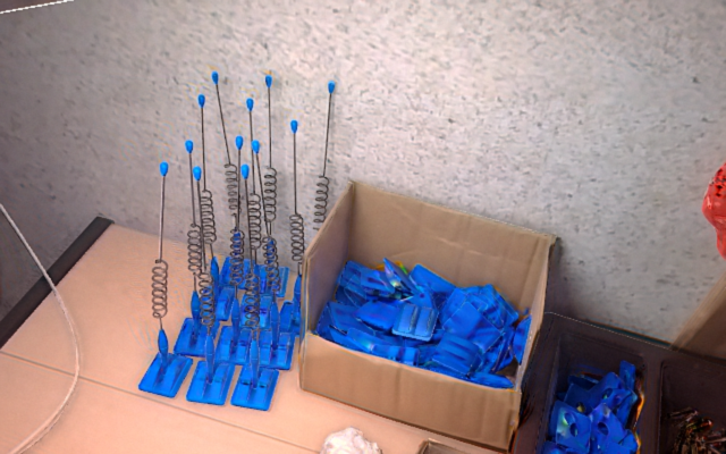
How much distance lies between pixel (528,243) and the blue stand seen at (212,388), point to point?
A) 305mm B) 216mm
A
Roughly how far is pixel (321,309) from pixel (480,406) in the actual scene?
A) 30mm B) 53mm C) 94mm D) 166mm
D
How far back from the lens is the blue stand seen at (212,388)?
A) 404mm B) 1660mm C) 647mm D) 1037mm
C
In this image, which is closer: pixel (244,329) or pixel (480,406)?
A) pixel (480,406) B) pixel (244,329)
A
